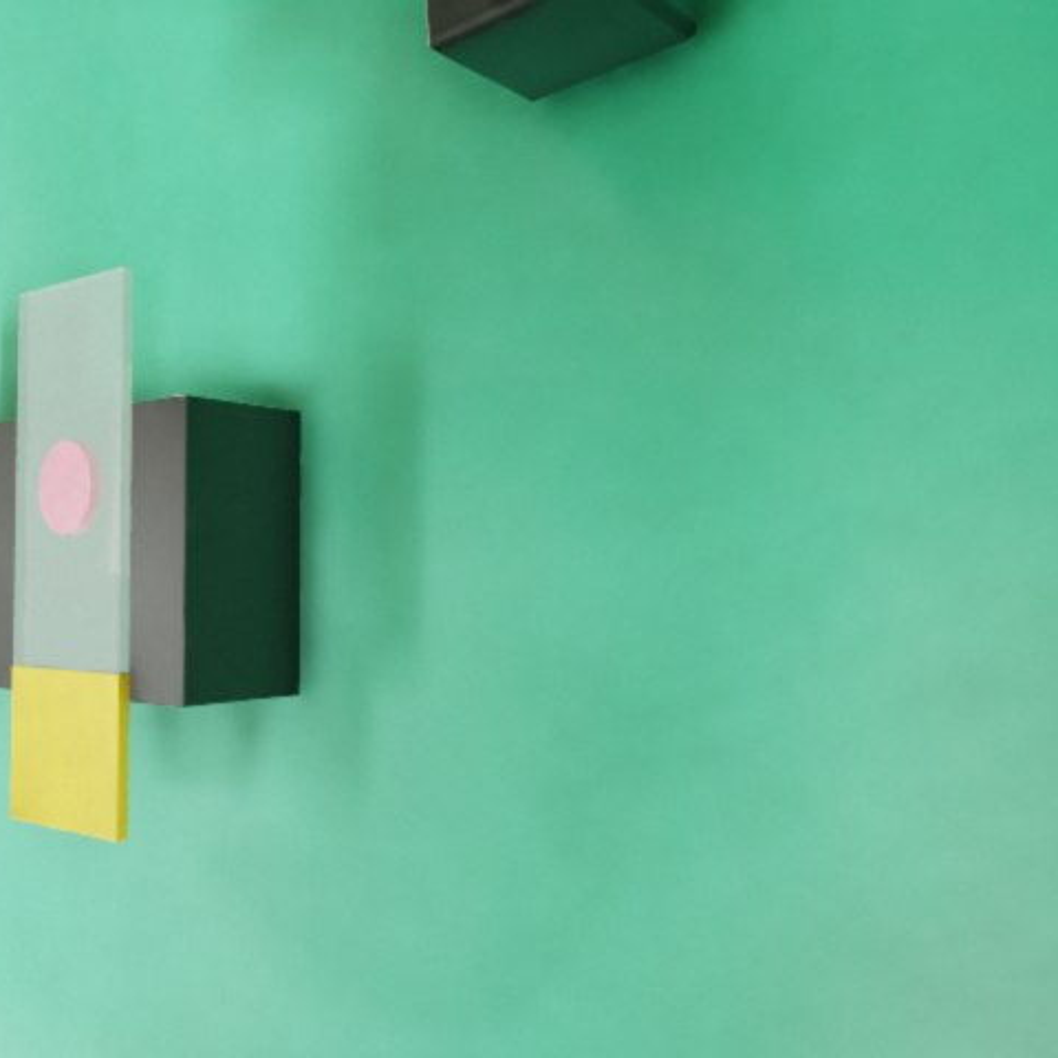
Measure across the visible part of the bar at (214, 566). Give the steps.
Real span ≈ 4.0 cm
Opposite edges: (213, 705), (216, 399)
Apparent span = √((216 − 213)² + (705 − 399)²) = 306 px
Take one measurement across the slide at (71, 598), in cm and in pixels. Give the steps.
Real span ≈ 7.6 cm
Opposite edges: (69, 830), (74, 280)
Apparent span = √((74 − 69)² + (830 − 280)²) = 550 px
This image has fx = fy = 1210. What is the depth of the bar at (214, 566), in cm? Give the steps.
Distance = focal length × real span ÷ apparent span = 1210 × 4.0 ÷ 306 = 15.8 cm
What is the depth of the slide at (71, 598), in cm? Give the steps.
Distance = focal length × real span ÷ apparent span = 1210 × 7.6 ÷ 550 = 16.7 cm
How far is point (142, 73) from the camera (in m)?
0.198
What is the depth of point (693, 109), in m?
0.134
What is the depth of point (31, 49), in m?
0.219
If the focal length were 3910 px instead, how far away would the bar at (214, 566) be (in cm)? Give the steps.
Distance = focal length × real span ÷ apparent span = 3910 × 4.0 ÷ 306 = 51.1 cm
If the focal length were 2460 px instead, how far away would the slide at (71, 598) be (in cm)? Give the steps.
Distance = focal length × real span ÷ apparent span = 2460 × 7.6 ÷ 550 = 34.0 cm
